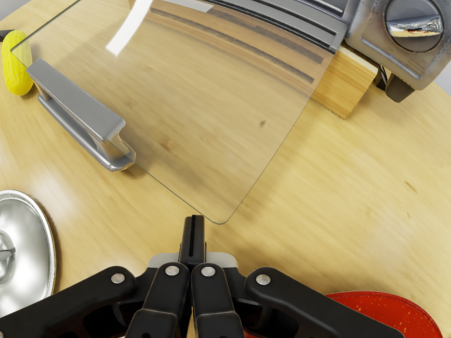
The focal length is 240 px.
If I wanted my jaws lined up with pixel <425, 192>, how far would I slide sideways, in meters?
right 0.221
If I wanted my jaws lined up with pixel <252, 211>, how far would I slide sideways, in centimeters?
right 3.8
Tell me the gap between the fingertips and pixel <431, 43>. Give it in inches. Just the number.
7.6
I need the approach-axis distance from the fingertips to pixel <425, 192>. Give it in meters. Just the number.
0.038
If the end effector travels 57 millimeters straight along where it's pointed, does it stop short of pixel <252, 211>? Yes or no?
no
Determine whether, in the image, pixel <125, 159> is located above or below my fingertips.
above
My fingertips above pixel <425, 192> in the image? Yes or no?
no
